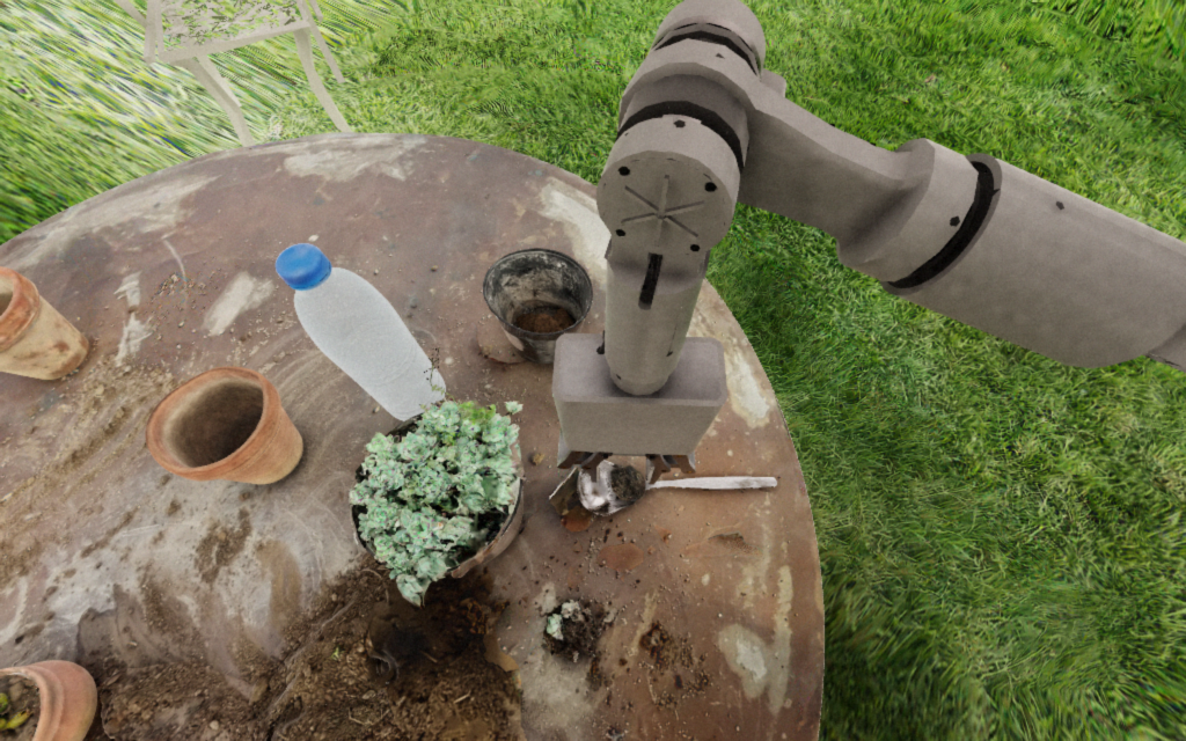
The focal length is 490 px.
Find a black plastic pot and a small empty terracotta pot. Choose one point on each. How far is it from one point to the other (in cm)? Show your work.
Black plastic pot: pixel (522, 278), depth ≈ 58.5 cm
Small empty terracotta pot: pixel (218, 402), depth ≈ 50.1 cm
Gap in the image plane ≈ 33.1 cm
Depth gap = 58.5 - 50.1 = 8.4 cm
Total distance = sqrt(gap in the image plane^2 + depth gap^2) = sqrt(33.1^2 + 8.4^2) = 34.1 cm
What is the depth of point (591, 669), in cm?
44.4
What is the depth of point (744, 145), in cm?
16.6
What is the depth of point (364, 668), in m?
0.435
